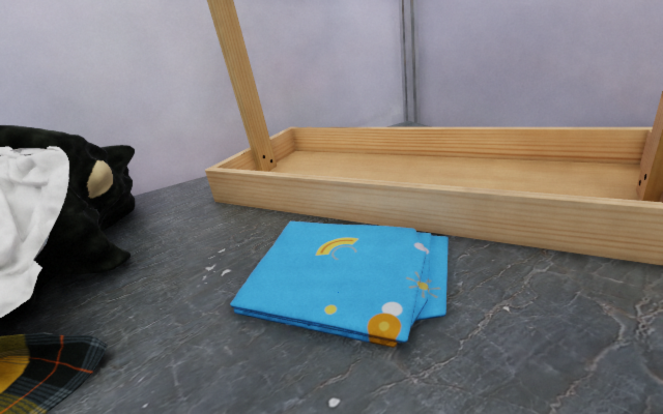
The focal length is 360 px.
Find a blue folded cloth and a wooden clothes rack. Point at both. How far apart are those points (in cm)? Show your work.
Blue folded cloth: pixel (364, 284), depth ≈ 32.7 cm
Wooden clothes rack: pixel (384, 172), depth ≈ 57.2 cm
Difference across the image ≈ 13.5 cm
Depth difference = 57.2 - 32.7 = 24.5 cm
Distance = √(difference across the image² + depth difference²) = √(13.5² + 24.5²) = 28.0 cm
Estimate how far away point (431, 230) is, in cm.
41.3
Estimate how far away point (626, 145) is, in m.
0.471
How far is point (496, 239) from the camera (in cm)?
38.0
